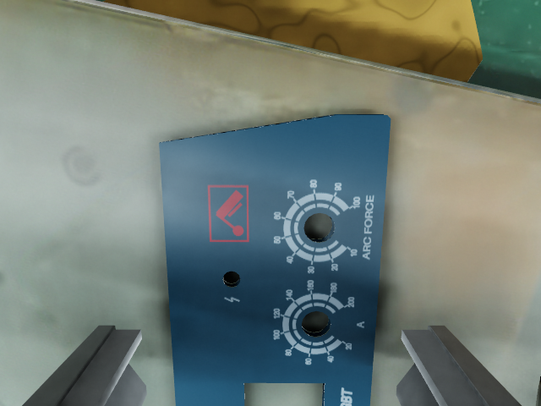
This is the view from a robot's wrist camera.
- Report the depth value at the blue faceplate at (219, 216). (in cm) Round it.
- roughly 11 cm
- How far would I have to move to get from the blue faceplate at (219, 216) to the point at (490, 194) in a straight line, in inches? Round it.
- roughly 3 in
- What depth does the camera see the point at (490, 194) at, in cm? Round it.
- roughly 11 cm
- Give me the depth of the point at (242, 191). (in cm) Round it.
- roughly 10 cm
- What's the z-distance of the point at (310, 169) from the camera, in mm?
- roughly 103 mm
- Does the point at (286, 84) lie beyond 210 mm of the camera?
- no
